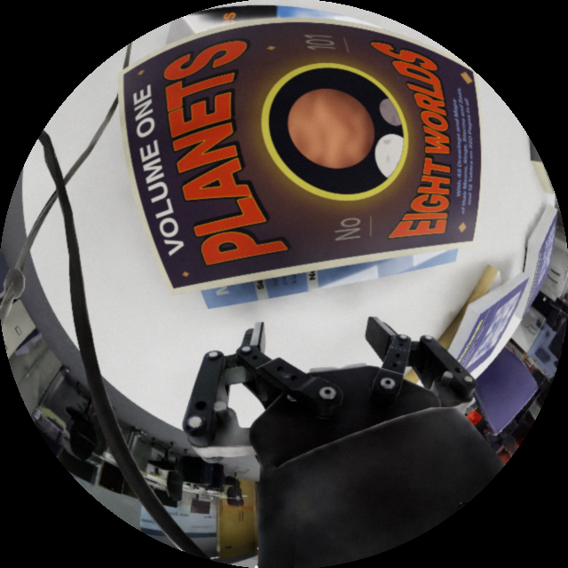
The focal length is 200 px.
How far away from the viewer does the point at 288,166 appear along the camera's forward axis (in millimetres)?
67

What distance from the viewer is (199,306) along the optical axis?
0.15 metres

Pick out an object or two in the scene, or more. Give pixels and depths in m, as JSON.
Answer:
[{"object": "dark blue book", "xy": [477, 316], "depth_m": 0.134}, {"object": "dark brown book", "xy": [232, 205], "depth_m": 0.073}]

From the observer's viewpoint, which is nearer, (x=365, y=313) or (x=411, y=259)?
(x=411, y=259)

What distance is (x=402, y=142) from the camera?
61mm

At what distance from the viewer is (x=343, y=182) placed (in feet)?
0.23

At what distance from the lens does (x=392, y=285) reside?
162mm

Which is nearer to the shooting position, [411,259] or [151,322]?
[411,259]

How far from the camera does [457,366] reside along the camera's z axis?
7.1 cm

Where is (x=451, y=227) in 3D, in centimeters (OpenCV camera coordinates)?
(9.9, -3.3, 8.3)

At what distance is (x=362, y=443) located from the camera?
0.03m

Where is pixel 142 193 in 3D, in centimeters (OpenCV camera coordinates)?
(-6.2, -4.0, 6.5)

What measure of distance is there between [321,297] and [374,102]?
0.14 meters

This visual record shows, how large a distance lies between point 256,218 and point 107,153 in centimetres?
14.9

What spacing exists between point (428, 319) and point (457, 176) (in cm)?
17.9

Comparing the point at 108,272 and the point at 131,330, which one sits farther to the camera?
the point at 131,330

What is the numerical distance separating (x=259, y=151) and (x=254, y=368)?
0.317ft

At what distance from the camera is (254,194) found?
7.2cm
